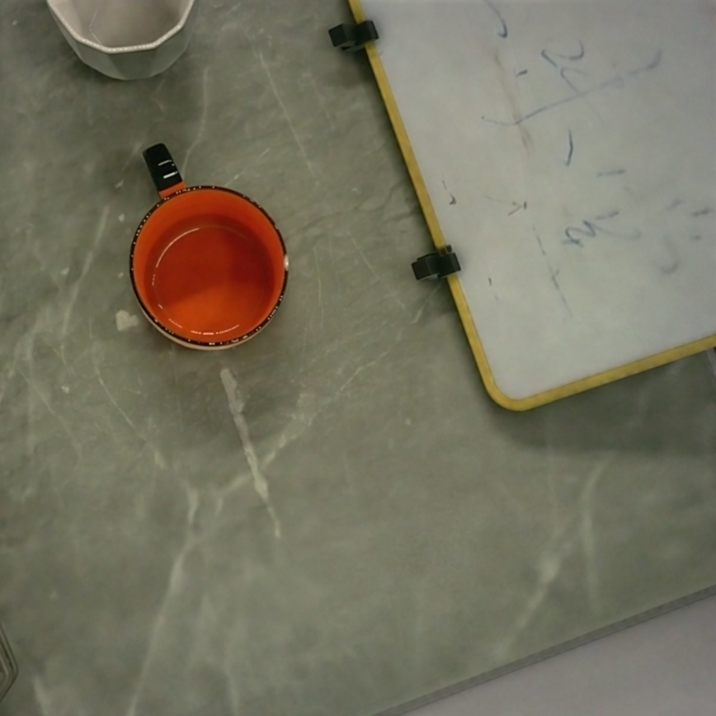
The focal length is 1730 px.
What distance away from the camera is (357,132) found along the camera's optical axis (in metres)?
1.057

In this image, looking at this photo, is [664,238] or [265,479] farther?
[265,479]

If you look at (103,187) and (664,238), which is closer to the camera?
(664,238)

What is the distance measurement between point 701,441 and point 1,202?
0.449 m

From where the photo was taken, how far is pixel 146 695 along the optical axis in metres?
1.028

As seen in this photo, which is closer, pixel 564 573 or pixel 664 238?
pixel 664 238

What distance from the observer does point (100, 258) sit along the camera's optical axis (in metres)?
1.040

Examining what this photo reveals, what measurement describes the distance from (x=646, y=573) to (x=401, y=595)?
15.0 cm

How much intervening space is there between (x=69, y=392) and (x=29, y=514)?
0.076 m

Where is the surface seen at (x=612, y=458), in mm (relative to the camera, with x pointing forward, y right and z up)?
(1059, 156, -61)

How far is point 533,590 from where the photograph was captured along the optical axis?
105.0 centimetres

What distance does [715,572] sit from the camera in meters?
1.060

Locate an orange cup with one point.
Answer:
[202,272]

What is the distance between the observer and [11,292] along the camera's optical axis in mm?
1035

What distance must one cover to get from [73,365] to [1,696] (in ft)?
0.656

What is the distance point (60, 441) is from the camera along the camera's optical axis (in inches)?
40.63

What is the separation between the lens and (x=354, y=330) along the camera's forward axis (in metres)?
1.050

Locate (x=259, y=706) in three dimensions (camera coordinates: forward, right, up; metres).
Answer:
(1.033, -0.059, -0.208)
